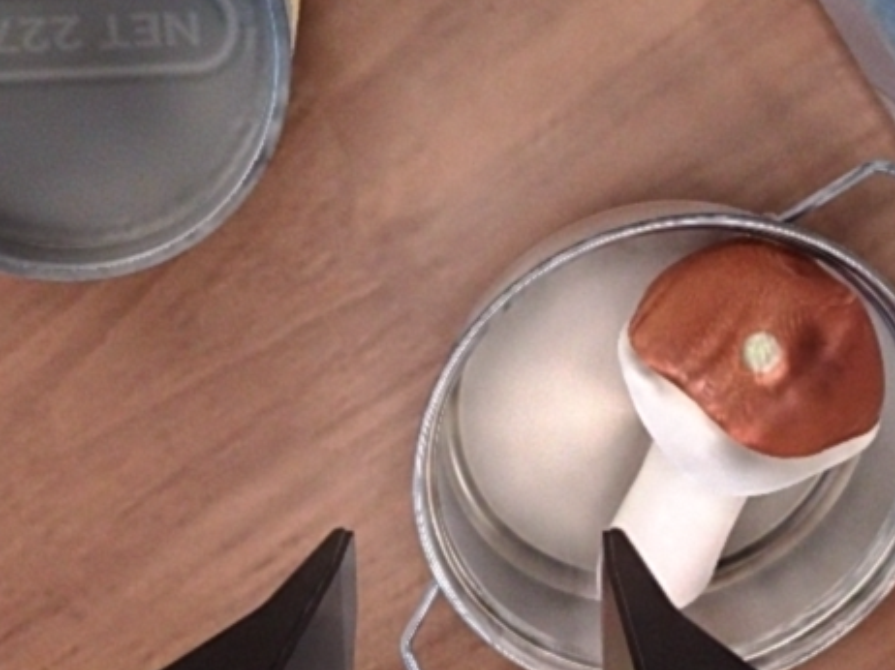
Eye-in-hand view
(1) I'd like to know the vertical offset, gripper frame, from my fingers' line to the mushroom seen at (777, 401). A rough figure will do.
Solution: 0.01m up
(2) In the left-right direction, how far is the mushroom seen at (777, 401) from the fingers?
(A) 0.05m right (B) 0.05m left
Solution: (A)
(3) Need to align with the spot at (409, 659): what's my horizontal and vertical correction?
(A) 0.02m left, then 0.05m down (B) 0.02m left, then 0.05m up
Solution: (A)
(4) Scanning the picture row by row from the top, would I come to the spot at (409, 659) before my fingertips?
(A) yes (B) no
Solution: (B)
